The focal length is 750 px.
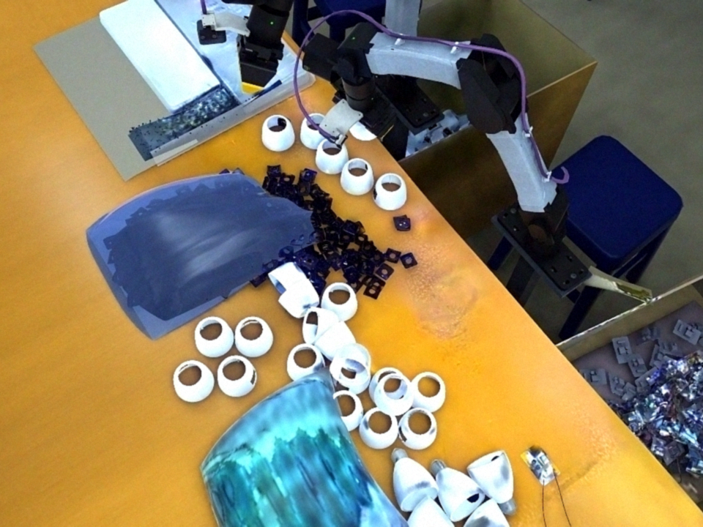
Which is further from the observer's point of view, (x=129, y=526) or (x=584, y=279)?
(x=584, y=279)

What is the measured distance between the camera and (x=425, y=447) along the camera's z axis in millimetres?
1270

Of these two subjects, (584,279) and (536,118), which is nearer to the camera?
(584,279)

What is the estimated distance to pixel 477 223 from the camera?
2226mm

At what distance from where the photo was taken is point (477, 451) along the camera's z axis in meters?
1.271

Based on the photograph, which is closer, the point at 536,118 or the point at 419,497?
the point at 419,497

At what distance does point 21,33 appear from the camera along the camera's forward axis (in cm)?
167.3

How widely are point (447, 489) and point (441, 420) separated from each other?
138 mm

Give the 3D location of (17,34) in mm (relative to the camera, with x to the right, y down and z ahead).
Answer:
(-724, -498, 1670)

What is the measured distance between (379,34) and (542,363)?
646mm

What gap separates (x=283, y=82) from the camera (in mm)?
1593

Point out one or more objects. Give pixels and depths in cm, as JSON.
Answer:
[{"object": "white housing", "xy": [417, 444], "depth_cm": 125.2}, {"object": "flat sheet", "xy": [74, 57], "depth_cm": 163.9}, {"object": "white rectangular slab", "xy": [162, 50], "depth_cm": 162.6}]

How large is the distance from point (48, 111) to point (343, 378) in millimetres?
848

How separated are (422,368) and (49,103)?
948mm

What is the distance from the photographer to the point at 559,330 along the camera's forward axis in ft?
6.997

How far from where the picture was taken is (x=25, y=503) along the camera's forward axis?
1.227 meters

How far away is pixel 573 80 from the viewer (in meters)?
1.765

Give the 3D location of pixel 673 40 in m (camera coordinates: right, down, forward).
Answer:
(1.175, -0.814, 2.672)
